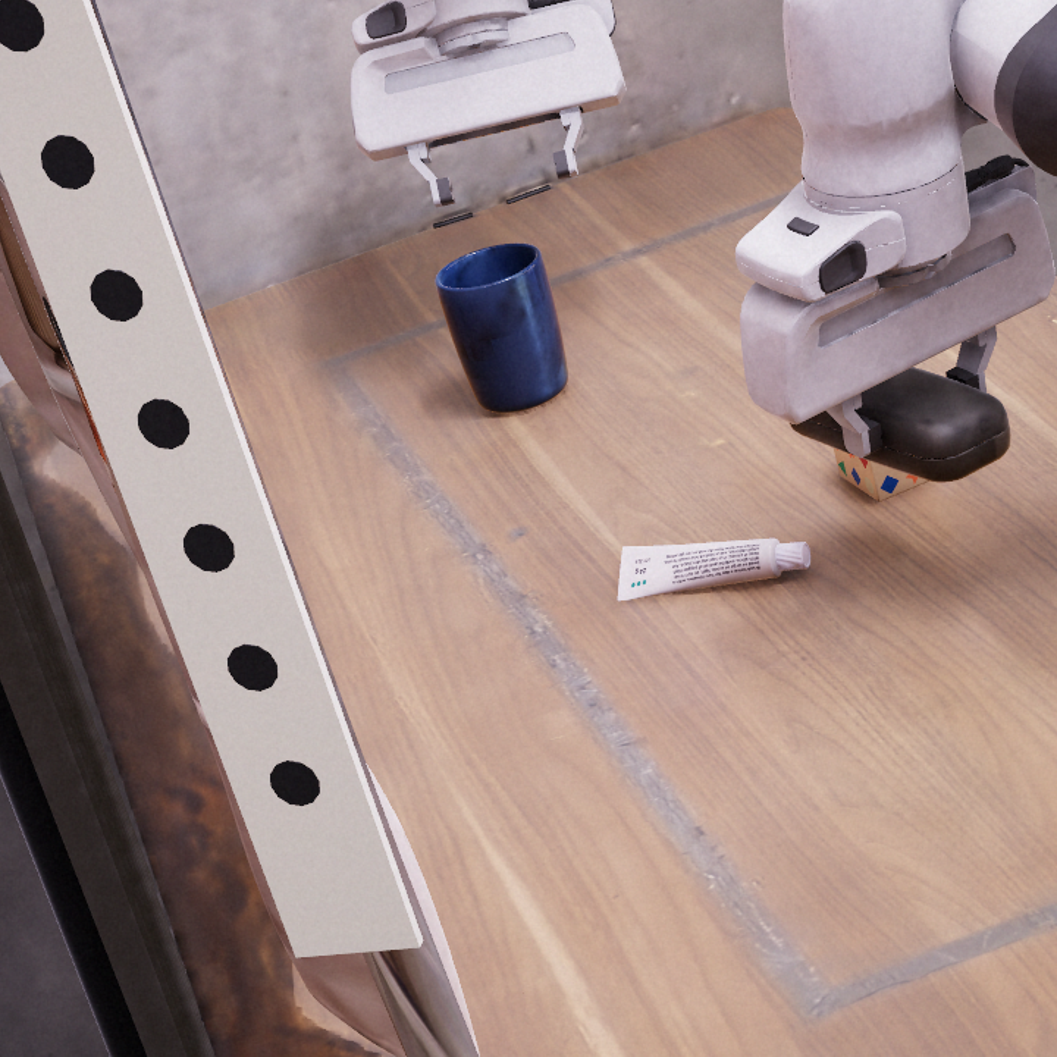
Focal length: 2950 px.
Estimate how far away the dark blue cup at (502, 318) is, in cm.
224.3
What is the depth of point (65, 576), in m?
2.136
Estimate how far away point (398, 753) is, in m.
1.759
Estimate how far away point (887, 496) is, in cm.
187.2
